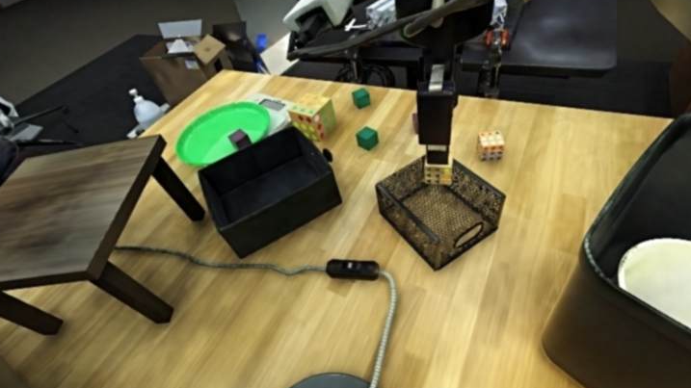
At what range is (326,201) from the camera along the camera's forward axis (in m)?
0.459

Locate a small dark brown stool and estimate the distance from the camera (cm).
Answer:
(38,245), 32.1 cm

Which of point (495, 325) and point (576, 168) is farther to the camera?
point (576, 168)

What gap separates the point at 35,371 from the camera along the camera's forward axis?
15.46 inches

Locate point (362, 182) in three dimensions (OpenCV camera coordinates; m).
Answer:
(0.026, -0.017, 0.501)

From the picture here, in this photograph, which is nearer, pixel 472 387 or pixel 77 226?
pixel 472 387

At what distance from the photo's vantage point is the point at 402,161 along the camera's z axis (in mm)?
516

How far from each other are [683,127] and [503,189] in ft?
0.644

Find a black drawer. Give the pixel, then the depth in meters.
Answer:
(295, 193), 0.421 meters

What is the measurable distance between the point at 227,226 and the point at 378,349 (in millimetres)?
221

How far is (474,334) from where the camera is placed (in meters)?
0.334

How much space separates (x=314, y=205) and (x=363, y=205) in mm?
71

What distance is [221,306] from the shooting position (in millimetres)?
405

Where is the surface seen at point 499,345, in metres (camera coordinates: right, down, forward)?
(0.149, 0.147, 0.324)

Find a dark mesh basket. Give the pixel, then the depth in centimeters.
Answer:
(497,193), 36.8 centimeters

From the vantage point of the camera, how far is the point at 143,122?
73.61 inches

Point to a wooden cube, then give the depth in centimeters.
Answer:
(315, 124), 55.7 centimeters

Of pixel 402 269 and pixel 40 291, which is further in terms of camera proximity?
pixel 40 291

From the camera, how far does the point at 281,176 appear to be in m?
0.523

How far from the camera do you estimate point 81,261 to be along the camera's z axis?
0.972 ft

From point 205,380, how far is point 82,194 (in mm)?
246
